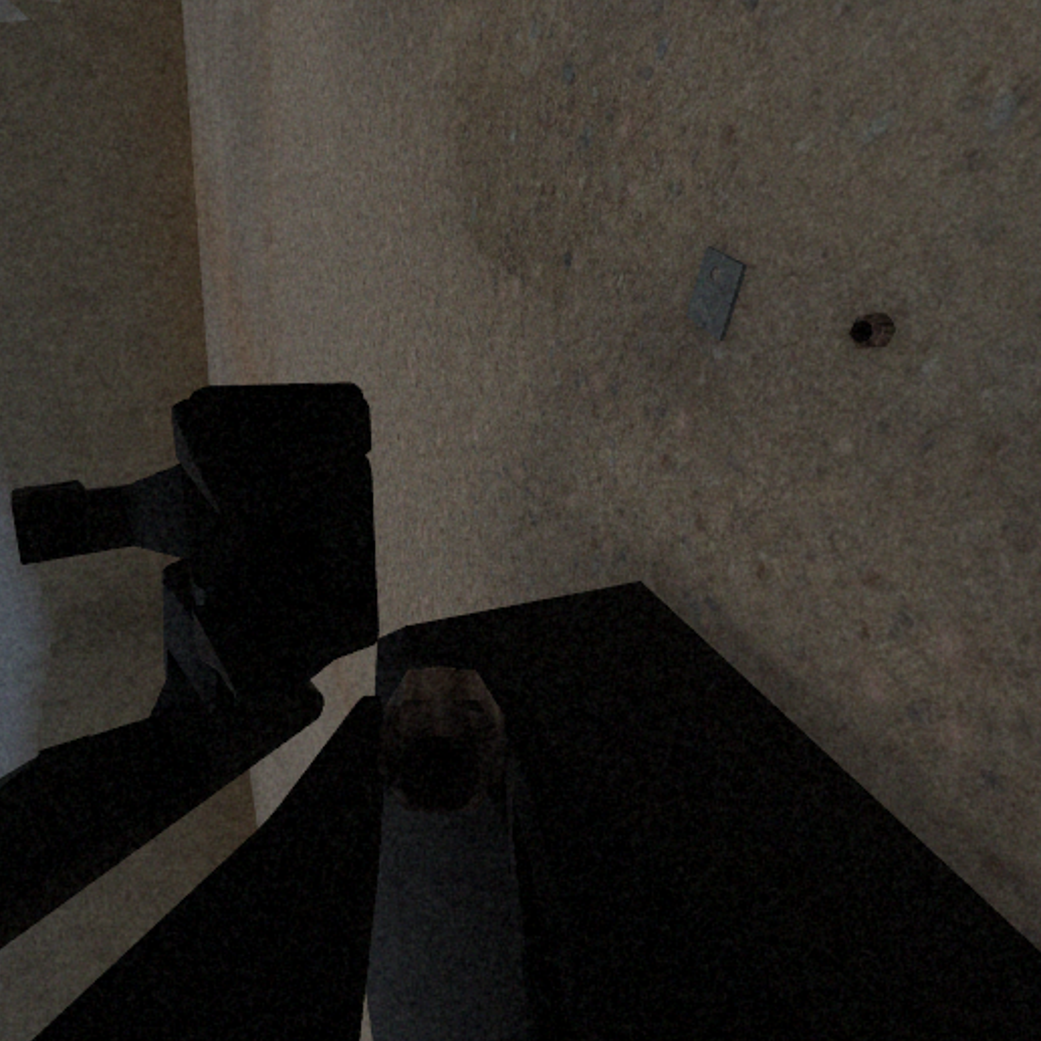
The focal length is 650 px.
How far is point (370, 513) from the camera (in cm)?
24.8
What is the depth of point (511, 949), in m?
0.341
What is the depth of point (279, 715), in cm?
51.2
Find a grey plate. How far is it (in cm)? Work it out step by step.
Location: (723, 275)
Edge pixels: (704, 330), (727, 254)
Size in pixels = sqrt((727 - 704)^2 + (330 - 254)^2) = 79 px
Physical size ≈ 5.7 cm
Distance = focal length * physical size / size in pixels = 650 * 5.7 / 79 = 46.9 cm
